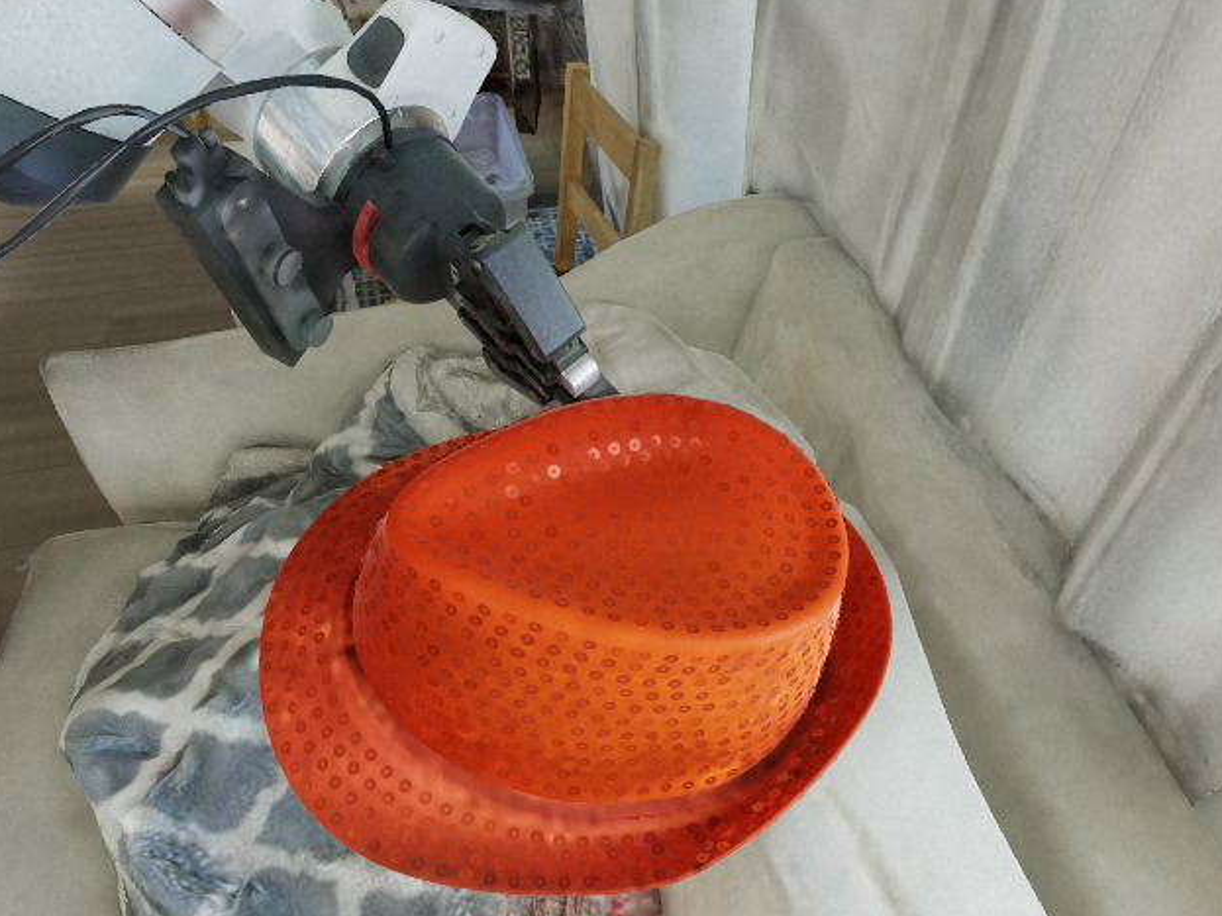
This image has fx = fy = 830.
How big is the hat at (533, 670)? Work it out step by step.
Real size ≈ 26.2 cm
Endpoints: (275, 751), (876, 563)
Size in pixels = √((876 - 275)² + (751 - 563)²) = 630 px
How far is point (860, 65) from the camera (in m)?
0.811
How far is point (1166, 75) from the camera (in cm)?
47.2
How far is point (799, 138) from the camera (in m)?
0.901
